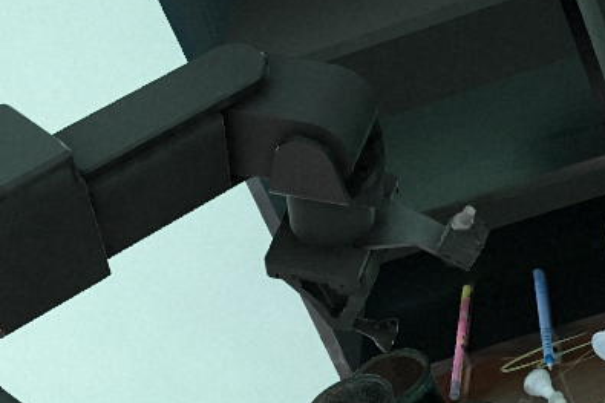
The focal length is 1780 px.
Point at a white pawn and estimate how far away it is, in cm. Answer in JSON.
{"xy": [538, 382], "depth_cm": 129.6}
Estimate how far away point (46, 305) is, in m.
1.056
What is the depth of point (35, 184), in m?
1.013
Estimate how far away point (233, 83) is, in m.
1.101
